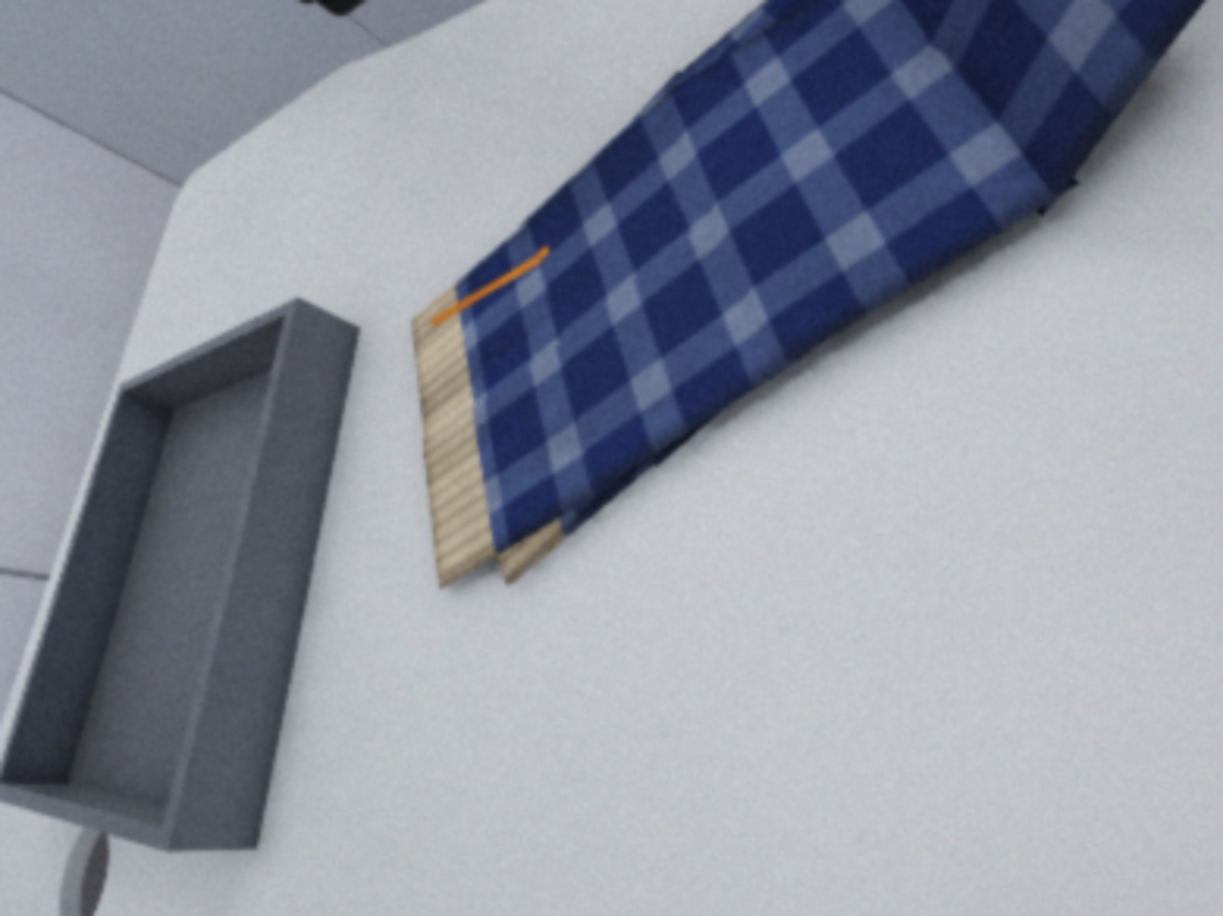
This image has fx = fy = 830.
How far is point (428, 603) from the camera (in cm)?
33.3
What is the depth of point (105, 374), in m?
0.72
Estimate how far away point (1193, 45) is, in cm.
21.5
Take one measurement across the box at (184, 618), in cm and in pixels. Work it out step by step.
Real size ≈ 24.8 cm
Endpoints: (118, 836), (280, 305)
Size in the image = √((280 − 118)² + (836 − 305)²) = 555 px
